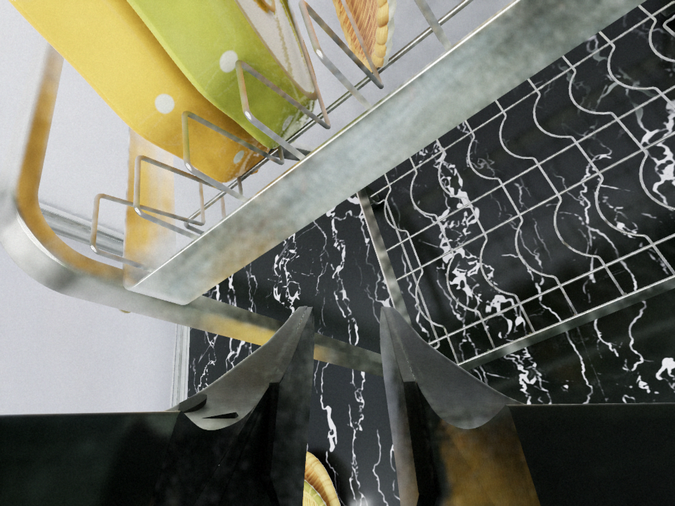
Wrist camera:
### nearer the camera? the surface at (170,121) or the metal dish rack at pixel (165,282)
The surface at (170,121)

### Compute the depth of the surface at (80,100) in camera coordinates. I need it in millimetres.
565 millimetres

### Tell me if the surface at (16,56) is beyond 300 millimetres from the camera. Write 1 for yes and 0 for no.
1

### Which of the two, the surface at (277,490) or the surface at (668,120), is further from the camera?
The surface at (668,120)

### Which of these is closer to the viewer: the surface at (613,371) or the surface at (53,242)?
The surface at (53,242)

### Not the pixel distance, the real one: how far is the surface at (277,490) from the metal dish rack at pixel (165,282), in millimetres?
135 millimetres

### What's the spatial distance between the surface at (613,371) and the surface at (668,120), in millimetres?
253 millimetres

